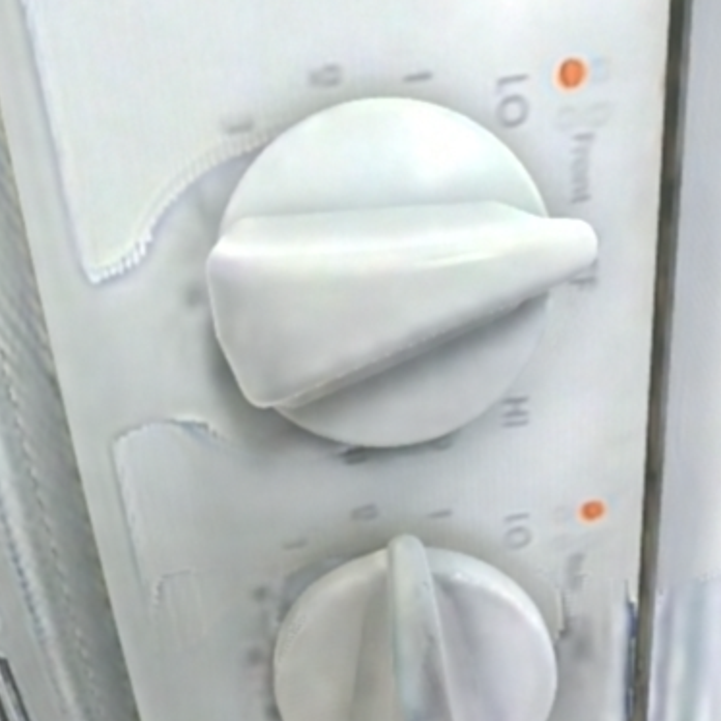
Input: Camera-to-burner knob at (374, 217) range? Use cm. Reply in plain English.
Output: Estimated at 7.7 cm.
Input: Tell me the distance from the viewpoint to the point at (259, 304). Use cm. Reply in plain English.
Output: Depth: 6.6 cm.
Input: The point at (4, 544) is how far from the camera? Use cm. Reply in plain English.
Output: I'd say 11.7 cm.
